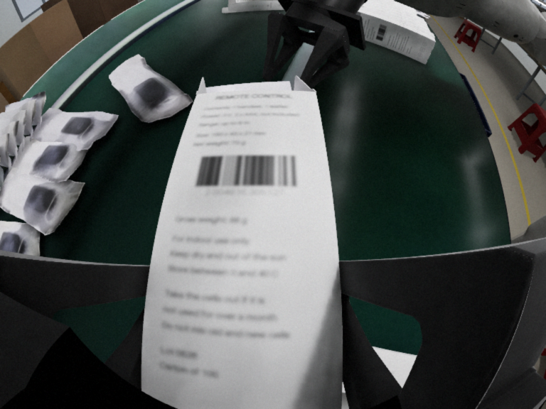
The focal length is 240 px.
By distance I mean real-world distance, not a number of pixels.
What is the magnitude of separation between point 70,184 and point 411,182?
0.409 meters

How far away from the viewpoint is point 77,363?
0.033 ft

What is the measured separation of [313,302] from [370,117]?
272 mm

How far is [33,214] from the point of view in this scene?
194 millimetres

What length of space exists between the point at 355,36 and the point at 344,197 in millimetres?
179

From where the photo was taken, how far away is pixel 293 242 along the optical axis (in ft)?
0.235

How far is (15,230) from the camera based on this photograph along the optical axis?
18.3 centimetres

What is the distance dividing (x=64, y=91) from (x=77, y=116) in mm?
182

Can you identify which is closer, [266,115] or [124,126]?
[266,115]

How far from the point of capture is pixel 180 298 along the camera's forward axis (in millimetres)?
63

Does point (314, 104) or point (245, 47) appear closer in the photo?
point (314, 104)

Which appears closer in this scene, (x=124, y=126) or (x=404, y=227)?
(x=404, y=227)

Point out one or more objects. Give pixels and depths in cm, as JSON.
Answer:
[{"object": "white box", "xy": [260, 160], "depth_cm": 8.6}]

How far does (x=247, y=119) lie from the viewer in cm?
9.6

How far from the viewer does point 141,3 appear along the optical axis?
1.957 ft

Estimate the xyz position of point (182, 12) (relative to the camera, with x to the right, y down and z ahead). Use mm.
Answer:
(-266, -564, 497)

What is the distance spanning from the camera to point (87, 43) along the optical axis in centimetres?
44.6

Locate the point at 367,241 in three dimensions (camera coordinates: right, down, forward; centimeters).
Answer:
(8.4, 3.3, 19.9)
